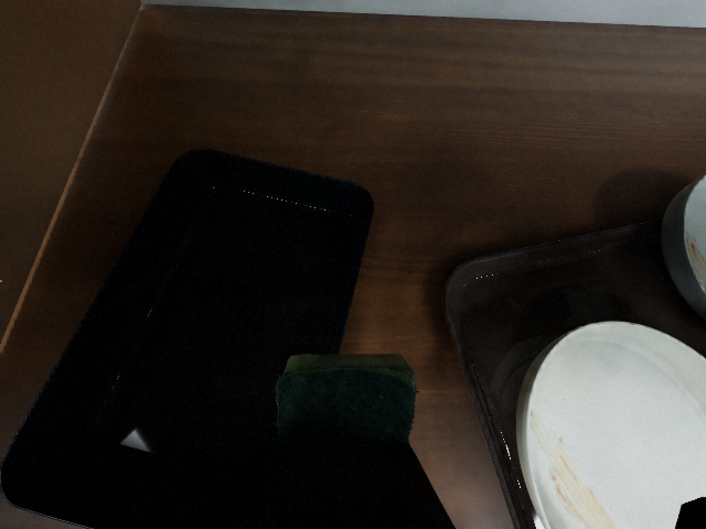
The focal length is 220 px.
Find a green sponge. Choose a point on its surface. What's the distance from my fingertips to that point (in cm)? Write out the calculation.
Where the fingertips would meet: pixel (346, 446), depth ≈ 9.1 cm
Green sponge: pixel (335, 403), depth ≈ 8.0 cm
Forward = object depth - fingertip depth = 8.0 - 9.1 = -1.1 cm
Right of the fingertips ≈ -0.4 cm
Down from the fingertips ≈ -2.5 cm
Total distance = sqrt(forward^2 + right^2 + down^2) = sqrt((-1.1)^2 + (-0.4)^2 + (-2.5)^2) = 2.8 cm
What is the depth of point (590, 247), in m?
0.228
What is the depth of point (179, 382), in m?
0.183
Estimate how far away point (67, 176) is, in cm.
23.2
